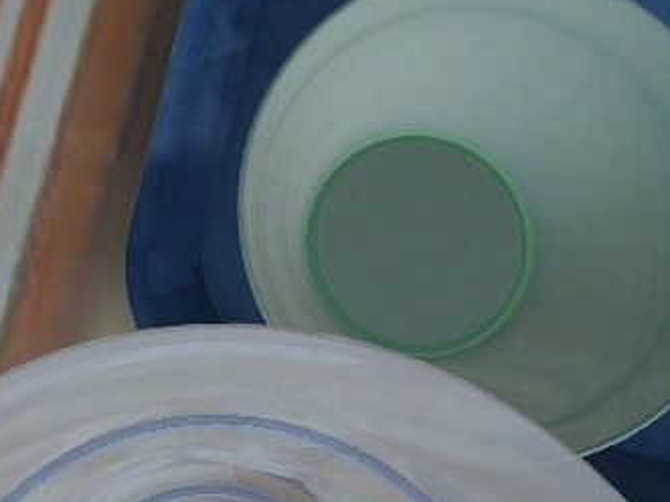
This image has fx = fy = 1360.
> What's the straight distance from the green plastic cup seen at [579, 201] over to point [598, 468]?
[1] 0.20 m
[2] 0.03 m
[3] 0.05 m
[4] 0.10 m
3
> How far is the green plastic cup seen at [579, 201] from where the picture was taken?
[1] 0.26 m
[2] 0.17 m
1
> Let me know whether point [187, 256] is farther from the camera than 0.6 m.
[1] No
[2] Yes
1
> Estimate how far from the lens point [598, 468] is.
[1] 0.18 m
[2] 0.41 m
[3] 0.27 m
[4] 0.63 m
3
